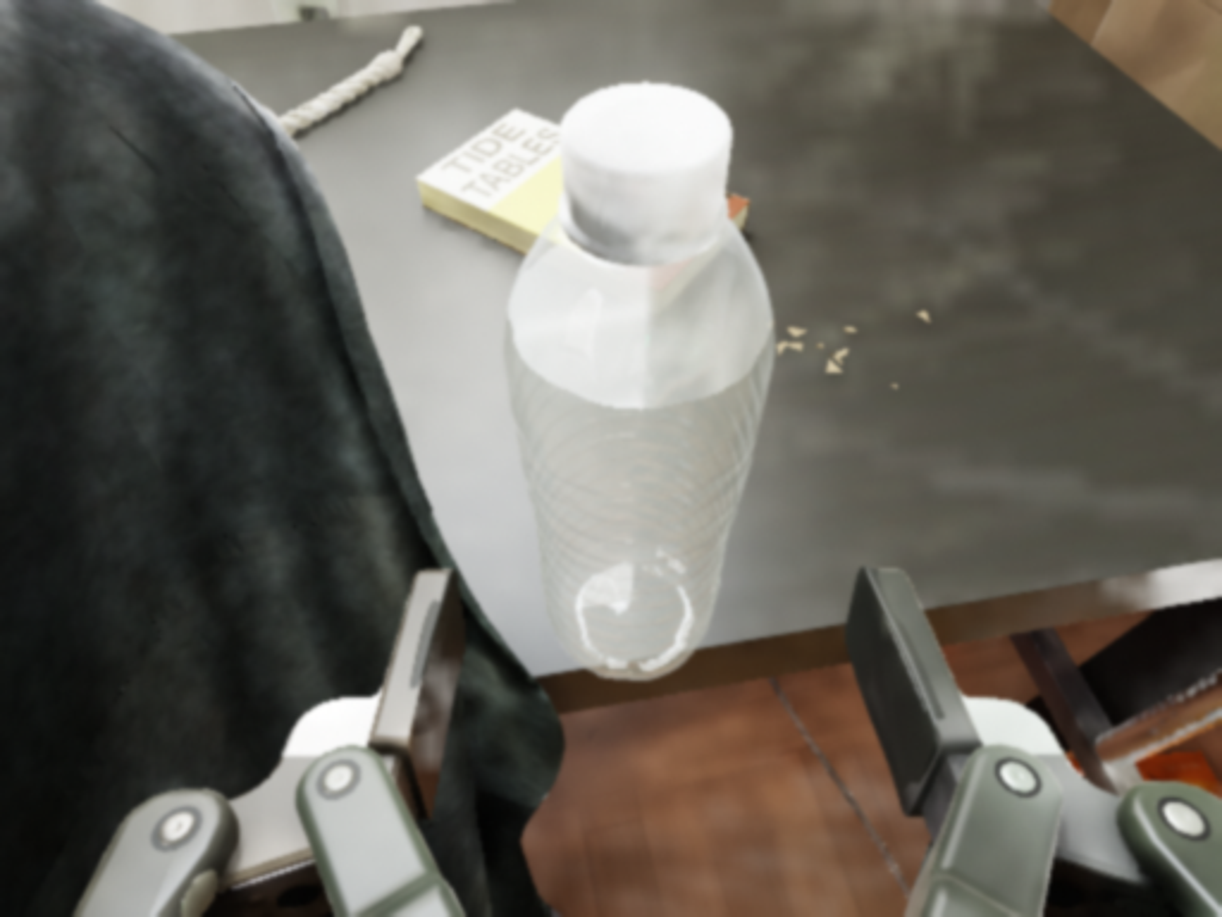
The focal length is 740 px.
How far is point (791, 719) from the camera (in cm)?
70.5
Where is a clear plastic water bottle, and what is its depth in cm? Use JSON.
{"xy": [688, 376], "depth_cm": 14.0}
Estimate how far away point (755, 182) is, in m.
0.450
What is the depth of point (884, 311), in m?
0.383
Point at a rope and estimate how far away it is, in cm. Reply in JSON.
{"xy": [356, 84], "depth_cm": 50.7}
